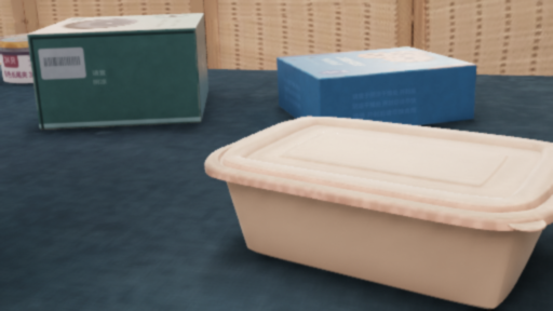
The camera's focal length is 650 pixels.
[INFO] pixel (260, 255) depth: 36.8 centimeters
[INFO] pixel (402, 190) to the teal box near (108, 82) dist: 42.3 centimeters
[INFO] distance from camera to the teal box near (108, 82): 64.4 centimeters
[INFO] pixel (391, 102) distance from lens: 60.6 centimeters
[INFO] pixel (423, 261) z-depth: 30.4 centimeters
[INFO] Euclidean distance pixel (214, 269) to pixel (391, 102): 30.9 centimeters
